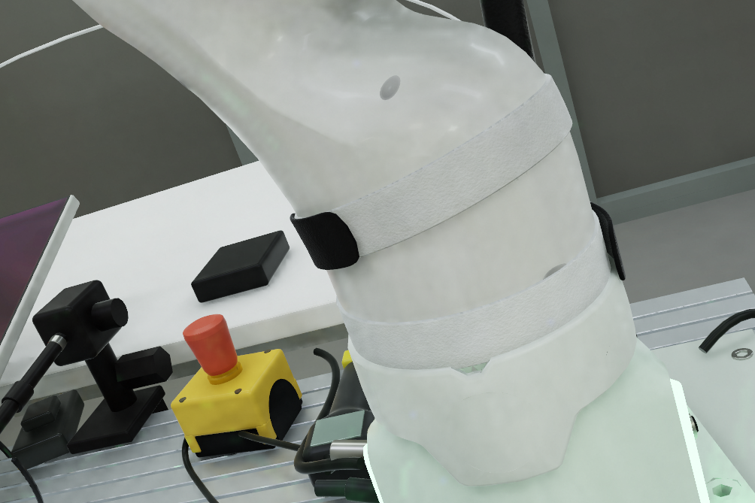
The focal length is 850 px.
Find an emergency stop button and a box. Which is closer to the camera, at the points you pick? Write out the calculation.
Emergency stop button: pixel (219, 403), depth: about 63.4 cm
Box: pixel (261, 266), depth: about 84.4 cm
Compare the depths: 63.4 < 84.4
Answer: emergency stop button
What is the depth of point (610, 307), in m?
0.326
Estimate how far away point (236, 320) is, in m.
0.793
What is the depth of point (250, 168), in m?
1.444
